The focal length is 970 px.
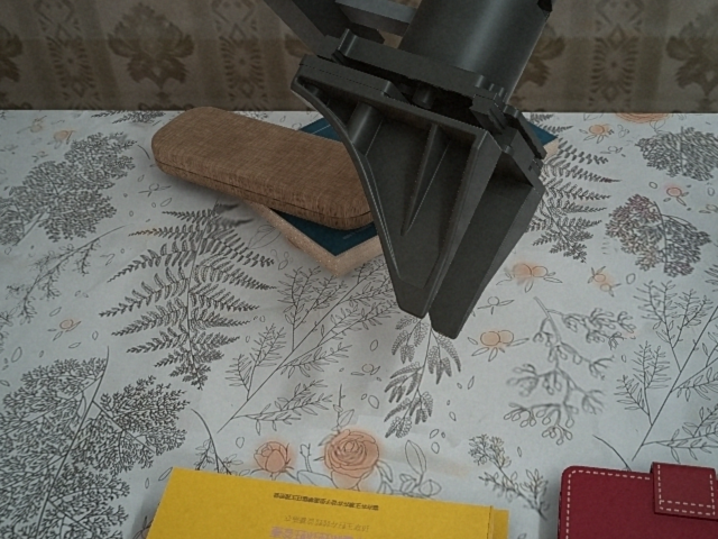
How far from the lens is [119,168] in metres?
0.67

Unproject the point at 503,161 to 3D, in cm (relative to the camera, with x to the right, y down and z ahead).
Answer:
(6.4, -4.8, 42.9)

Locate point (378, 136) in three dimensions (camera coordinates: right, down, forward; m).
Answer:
(0.009, -0.058, 0.428)

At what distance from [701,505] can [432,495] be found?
0.12 meters

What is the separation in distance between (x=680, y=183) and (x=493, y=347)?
0.19 m

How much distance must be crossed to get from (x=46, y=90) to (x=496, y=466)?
51.7 centimetres

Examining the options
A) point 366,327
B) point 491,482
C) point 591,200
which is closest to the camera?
point 491,482

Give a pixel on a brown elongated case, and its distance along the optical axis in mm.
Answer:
(306, 161), 598 mm

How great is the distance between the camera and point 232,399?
0.51 metres

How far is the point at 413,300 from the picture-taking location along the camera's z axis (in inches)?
15.90

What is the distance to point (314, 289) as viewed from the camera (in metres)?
0.56

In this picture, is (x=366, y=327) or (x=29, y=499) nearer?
(x=29, y=499)

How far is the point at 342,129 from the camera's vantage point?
421 mm

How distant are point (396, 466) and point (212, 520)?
0.10 metres

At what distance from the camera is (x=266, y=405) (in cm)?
50.1

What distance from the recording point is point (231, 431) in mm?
490

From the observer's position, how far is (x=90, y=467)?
479 millimetres

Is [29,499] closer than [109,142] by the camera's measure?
Yes
